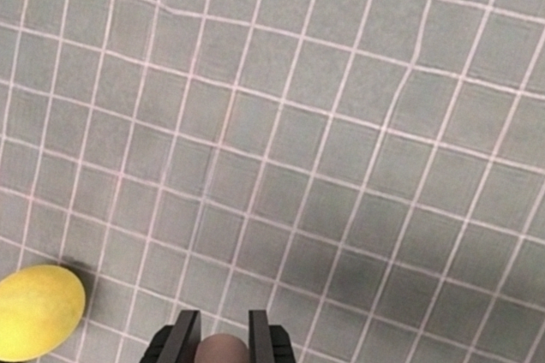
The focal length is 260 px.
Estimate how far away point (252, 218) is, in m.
0.210
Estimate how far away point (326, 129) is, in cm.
19.7
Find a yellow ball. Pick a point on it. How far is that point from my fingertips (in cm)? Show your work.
Where the fingertips would meet: at (222, 345), depth ≈ 9.4 cm
Yellow ball: at (47, 305), depth ≈ 18.6 cm
Forward = object depth − fingertip depth = 18.6 − 9.4 = 9.2 cm
Right of the fingertips ≈ -13.4 cm
Down from the fingertips ≈ 3.2 cm
Total distance = √(forward² + right² + down²) = √(9.2² + (-13.4)² + 3.2²) = 16.6 cm
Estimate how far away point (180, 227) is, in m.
0.219
